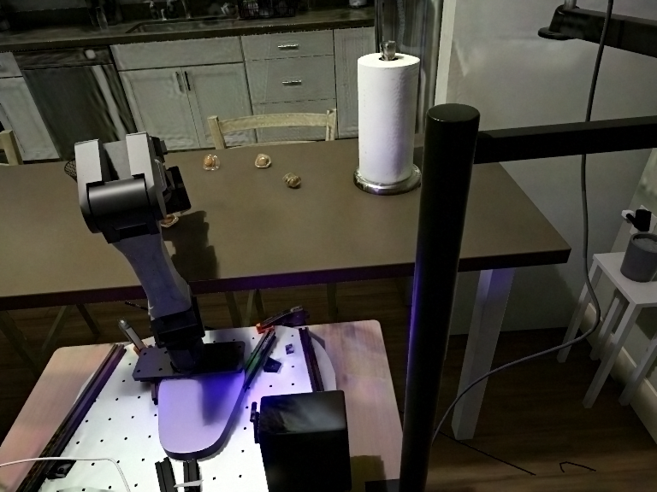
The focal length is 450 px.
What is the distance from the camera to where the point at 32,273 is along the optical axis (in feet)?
3.104

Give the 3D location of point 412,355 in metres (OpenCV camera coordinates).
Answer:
(0.081, 0.106, 0.428)

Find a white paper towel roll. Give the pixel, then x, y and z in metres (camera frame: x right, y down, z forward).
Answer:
(393,124), at (0.151, -0.282, 1.033)

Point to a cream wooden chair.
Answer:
[310,117]

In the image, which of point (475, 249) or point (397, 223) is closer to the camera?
point (475, 249)

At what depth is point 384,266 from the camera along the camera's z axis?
2.979ft

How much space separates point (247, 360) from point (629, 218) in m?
1.407

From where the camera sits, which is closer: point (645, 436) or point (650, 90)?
point (650, 90)

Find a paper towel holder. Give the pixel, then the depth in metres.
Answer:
(373, 187), 1.123 metres

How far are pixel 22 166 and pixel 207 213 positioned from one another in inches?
29.02

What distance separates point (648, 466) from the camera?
1.443m

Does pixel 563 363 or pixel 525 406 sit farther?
pixel 563 363

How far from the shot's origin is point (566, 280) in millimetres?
1769

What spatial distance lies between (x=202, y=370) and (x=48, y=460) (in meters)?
0.263

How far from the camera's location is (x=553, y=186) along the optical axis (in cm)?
150.7

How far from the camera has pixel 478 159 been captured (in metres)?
0.308

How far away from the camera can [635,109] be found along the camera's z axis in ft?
4.450

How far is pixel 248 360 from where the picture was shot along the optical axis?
836mm

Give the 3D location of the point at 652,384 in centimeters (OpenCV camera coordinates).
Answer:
(110.0, 47.2, 151.6)

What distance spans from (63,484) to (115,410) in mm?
131
